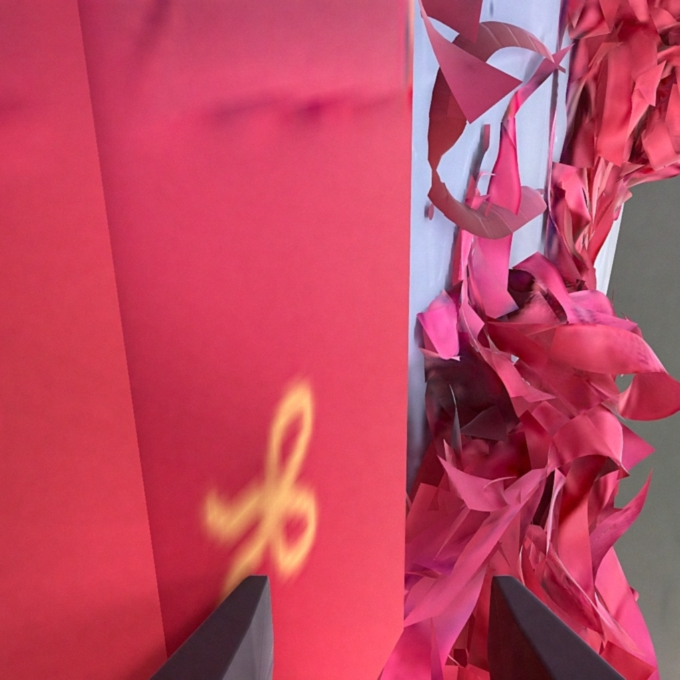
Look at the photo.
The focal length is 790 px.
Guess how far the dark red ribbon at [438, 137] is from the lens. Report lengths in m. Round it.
0.26
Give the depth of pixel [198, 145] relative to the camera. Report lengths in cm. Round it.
8
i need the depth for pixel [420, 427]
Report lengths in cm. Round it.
30
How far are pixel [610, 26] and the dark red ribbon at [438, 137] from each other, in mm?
268
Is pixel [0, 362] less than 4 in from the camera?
Yep
